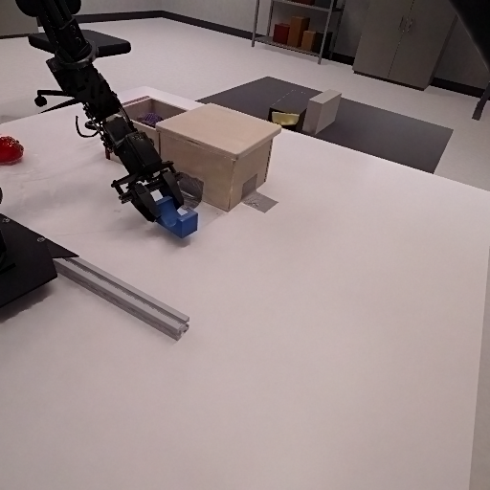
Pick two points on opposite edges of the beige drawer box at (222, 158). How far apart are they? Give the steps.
True size ≈ 19.4 cm
Endpoints: (159, 138), (267, 173)
Size in pixels = √((267 − 159)² + (173 − 138)²) = 114 px
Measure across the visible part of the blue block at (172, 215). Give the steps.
True size ≈ 6.0 cm
Endpoints: (158, 207), (197, 230)
Size in pixels = √((197 − 158)² + (230 − 207)²) = 45 px
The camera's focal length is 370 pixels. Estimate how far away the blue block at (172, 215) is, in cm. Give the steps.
Depth = focal length × true size / size in pixels = 370 × 6.0 / 45 = 49.3 cm
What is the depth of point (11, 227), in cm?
45.9
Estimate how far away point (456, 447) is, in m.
0.336
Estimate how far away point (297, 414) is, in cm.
34.2
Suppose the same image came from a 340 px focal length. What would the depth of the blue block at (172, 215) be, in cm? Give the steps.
Depth = focal length × true size / size in pixels = 340 × 6.0 / 45 = 45.3 cm
